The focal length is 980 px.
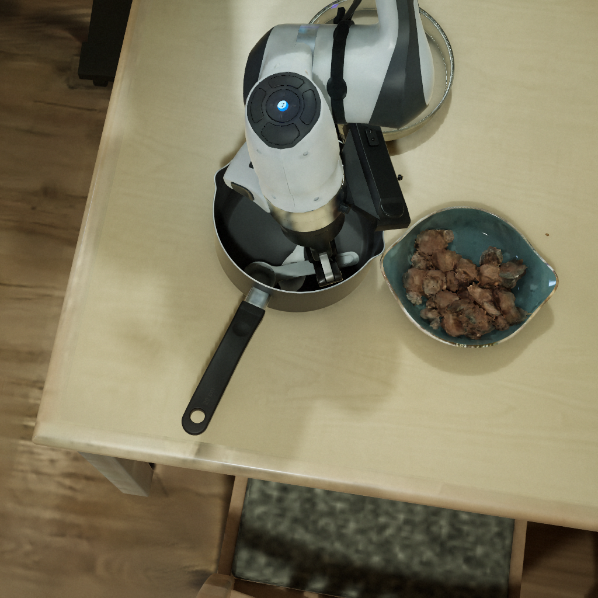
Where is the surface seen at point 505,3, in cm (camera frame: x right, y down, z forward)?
(28.4, -40.7, 135.2)

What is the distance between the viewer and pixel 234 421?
3.810 ft

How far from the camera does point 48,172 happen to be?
206.9 cm

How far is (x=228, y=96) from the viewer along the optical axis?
50.63 inches

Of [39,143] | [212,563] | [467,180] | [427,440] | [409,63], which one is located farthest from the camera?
[39,143]

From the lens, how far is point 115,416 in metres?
1.155

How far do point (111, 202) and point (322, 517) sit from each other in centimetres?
57.0

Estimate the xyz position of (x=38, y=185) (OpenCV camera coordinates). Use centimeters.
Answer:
(-54.6, -23.8, 205.9)

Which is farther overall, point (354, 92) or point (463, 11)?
point (463, 11)

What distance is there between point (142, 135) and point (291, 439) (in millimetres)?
436

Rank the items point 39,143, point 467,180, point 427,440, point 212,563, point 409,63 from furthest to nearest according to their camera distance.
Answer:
1. point 39,143
2. point 212,563
3. point 467,180
4. point 427,440
5. point 409,63

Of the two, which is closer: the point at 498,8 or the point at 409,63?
the point at 409,63

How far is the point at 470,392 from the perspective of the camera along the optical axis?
3.898 feet

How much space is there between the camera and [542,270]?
3.935 ft

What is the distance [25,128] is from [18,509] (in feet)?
2.627

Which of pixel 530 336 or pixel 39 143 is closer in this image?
pixel 530 336

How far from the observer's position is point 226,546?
145.2 centimetres

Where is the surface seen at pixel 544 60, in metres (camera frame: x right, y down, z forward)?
(0.333, -0.323, 1.329)

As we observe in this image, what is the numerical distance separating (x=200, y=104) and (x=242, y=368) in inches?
14.09

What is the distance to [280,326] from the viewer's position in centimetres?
119.8

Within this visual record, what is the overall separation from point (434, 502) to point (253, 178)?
17.24 inches

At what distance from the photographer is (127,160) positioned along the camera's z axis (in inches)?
49.25

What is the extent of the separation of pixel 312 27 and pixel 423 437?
1.629 ft
